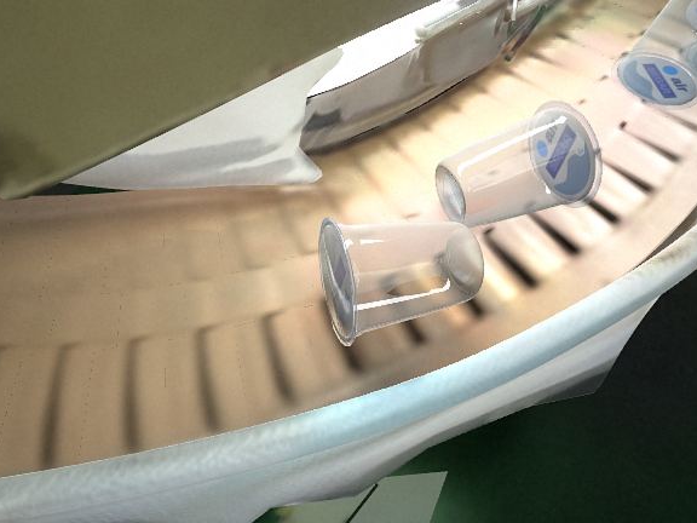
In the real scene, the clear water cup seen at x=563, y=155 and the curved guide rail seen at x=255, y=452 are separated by 24 centimeters, point to point.
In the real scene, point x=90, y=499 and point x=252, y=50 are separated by 19 centimeters, point to point.
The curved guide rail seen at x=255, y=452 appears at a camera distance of 19 centimeters.
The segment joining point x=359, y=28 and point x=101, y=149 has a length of 10 centimeters.
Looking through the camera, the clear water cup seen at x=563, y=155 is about 29 centimeters away.
